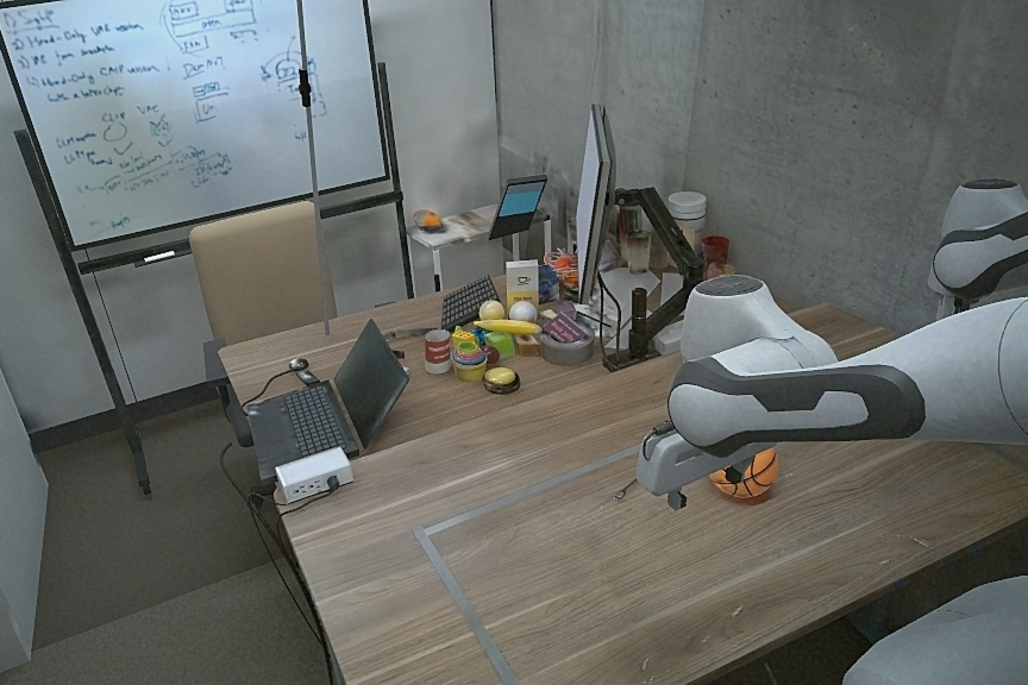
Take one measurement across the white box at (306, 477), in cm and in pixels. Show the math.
True size ~ 14.1 cm
Edges: (280, 486), (349, 463)
Size in pixels = sqrt((349 - 280)**2 + (486 - 463)**2) = 73 px
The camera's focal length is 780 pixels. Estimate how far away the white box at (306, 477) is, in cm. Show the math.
Depth = focal length * true size / size in pixels = 780 * 14.1 / 73 = 150.7 cm
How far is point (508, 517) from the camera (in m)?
1.433
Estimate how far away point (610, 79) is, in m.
2.631
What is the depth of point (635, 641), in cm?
117.3
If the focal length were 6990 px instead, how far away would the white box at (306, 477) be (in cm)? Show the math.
Depth = focal length * true size / size in pixels = 6990 * 14.1 / 73 = 1350.1 cm
